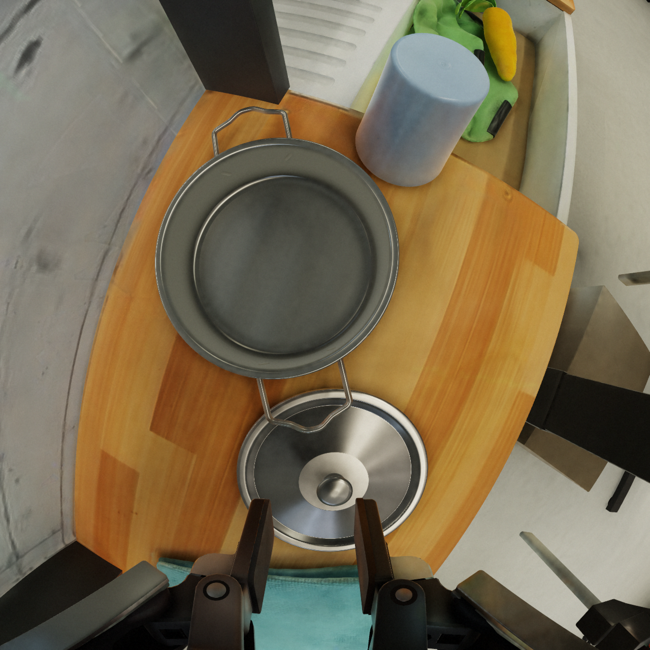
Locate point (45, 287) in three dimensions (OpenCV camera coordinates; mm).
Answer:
(-121, -16, 99)

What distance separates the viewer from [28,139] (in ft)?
0.197

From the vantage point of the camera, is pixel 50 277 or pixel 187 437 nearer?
pixel 50 277

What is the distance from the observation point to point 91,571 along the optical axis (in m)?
0.131

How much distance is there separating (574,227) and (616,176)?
40.3cm

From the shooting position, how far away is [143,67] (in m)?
0.091

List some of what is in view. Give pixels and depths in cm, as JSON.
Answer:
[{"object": "orange-yellow toy vegetable", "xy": [495, 22], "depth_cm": 18.5}, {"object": "cooking pot", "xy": [274, 217], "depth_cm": 14.3}, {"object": "light blue cup", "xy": [448, 90], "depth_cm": 8.0}]

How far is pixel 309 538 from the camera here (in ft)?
0.488

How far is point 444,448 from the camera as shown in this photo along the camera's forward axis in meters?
0.151

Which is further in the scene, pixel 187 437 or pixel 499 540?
pixel 499 540

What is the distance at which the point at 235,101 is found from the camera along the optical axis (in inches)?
5.61

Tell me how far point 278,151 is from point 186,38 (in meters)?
0.080

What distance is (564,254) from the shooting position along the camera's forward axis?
5.89 inches

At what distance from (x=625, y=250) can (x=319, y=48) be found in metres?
1.212

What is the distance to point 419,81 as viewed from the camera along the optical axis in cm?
8.0

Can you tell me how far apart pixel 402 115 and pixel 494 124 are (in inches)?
8.06

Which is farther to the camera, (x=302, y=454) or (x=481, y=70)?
(x=302, y=454)

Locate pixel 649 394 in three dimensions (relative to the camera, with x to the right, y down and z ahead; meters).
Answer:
(0.339, 0.073, 0.200)
